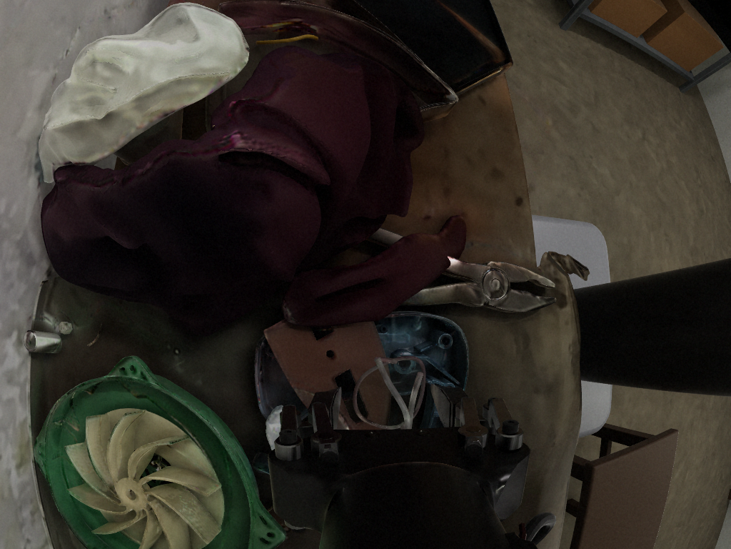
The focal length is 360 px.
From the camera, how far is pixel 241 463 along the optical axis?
20.4 centimetres

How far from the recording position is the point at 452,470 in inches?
3.28

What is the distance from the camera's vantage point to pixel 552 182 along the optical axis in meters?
0.999

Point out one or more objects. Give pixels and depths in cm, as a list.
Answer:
- white plastic bag [120,84]: 15.7 cm
- cream fan impeller [111,437]: 18.4 cm
- metal pliers [475,292]: 28.1 cm
- maroon cloth [338,170]: 16.7 cm
- eyeglasses [389,381]: 20.6 cm
- small metal tube [38,345]: 20.0 cm

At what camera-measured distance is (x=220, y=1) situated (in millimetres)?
307

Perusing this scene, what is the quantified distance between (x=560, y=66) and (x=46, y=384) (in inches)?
65.41

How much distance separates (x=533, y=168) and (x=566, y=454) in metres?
0.906

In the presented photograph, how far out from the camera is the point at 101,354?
9.41 inches

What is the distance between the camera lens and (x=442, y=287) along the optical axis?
0.278 meters

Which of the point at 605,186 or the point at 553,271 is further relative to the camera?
the point at 605,186

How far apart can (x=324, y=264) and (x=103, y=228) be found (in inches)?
6.61

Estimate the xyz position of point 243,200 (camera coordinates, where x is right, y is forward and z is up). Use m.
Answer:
(-0.052, 0.143, 0.031)

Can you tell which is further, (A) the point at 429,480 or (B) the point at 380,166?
(B) the point at 380,166

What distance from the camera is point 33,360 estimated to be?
207mm

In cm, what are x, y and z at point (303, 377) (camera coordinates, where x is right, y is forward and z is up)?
(-4.2, 23.5, -7.0)

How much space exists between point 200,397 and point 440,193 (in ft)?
0.870

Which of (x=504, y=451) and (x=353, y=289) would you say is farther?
(x=353, y=289)

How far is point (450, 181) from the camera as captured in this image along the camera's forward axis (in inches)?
12.37
